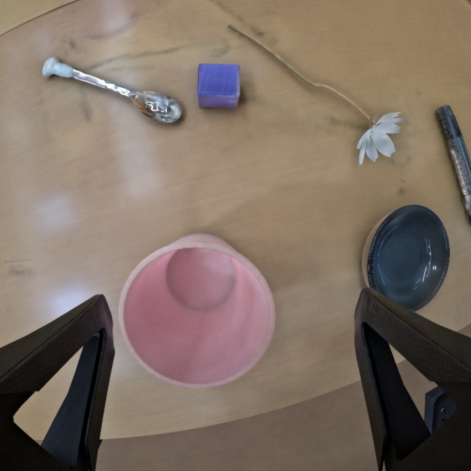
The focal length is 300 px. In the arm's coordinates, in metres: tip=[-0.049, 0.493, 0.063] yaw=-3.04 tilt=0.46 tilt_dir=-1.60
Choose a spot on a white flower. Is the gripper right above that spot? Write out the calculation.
White flower: pixel (375, 135)
Where the gripper would land: (218, 256)
Error right in the picture: about 0.131 m
Error up in the picture: about 0.096 m
Picture right, in the arm's axes = (cos(yaw), sin(yaw)) = (cos(-3.04), sin(-3.04)) = (-0.995, -0.101)
Picture up, in the arm's axes = (-sin(yaw), cos(yaw)) = (0.101, -0.995)
Move = error right * picture right + error up * picture up = 0.131 * (-0.995, -0.101) + 0.096 * (0.101, -0.995) = (-0.121, -0.109) m
New position = tip + move = (-0.049, 0.493) + (-0.121, -0.109) = (-0.170, 0.384) m
Length of the move = sqrt((-0.121)^2 + (-0.109)^2) = 0.163 m
Lined up (within 0.02 m)? 0.163 >= 0.02, so no
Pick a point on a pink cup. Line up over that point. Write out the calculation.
Pink cup: pixel (201, 309)
Where the gripper would land: (218, 256)
Error right in the picture: about -0.015 m
Error up in the picture: about -0.043 m
Picture right, in the arm's axes = (cos(yaw), sin(yaw)) = (cos(-3.04), sin(-3.04)) = (-0.995, -0.101)
Picture up, in the arm's axes = (-sin(yaw), cos(yaw)) = (0.101, -0.995)
Move = error right * picture right + error up * picture up = -0.015 * (-0.995, -0.101) + (-0.043) * (0.101, -0.995) = (0.011, 0.044) m
New position = tip + move = (-0.049, 0.493) + (0.011, 0.044) = (-0.038, 0.537) m
Length of the move = sqrt(0.011^2 + 0.044^2) = 0.045 m
Lined up already (within 0.02 m)? 0.045 >= 0.02, so no
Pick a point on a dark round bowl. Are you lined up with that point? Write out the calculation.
Dark round bowl: pixel (416, 235)
Where the gripper would land: (218, 256)
Error right in the picture: about 0.176 m
Error up in the picture: about 0.011 m
Picture right, in the arm's axes = (cos(yaw), sin(yaw)) = (cos(-3.04), sin(-3.04)) = (-0.995, -0.101)
Picture up, in the arm's axes = (-sin(yaw), cos(yaw)) = (0.101, -0.995)
Move = error right * picture right + error up * picture up = 0.176 * (-0.995, -0.101) + 0.011 * (0.101, -0.995) = (-0.174, -0.029) m
New position = tip + move = (-0.049, 0.493) + (-0.174, -0.029) = (-0.223, 0.464) m
Length of the move = sqrt((-0.174)^2 + (-0.029)^2) = 0.176 m
Lined up (within 0.02 m)? 0.176 >= 0.02, so no
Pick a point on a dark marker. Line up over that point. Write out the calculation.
Dark marker: pixel (463, 164)
Where the gripper would land: (218, 256)
Error right in the picture: about 0.244 m
Error up in the picture: about 0.080 m
Picture right, in the arm's axes = (cos(yaw), sin(yaw)) = (cos(-3.04), sin(-3.04)) = (-0.995, -0.101)
Picture up, in the arm's axes = (-sin(yaw), cos(yaw)) = (0.101, -0.995)
Move = error right * picture right + error up * picture up = 0.244 * (-0.995, -0.101) + 0.080 * (0.101, -0.995) = (-0.235, -0.104) m
New position = tip + move = (-0.049, 0.493) + (-0.235, -0.104) = (-0.284, 0.389) m
Length of the move = sqrt((-0.235)^2 + (-0.104)^2) = 0.257 m
Lined up already (within 0.02 m)? 0.257 >= 0.02, so no
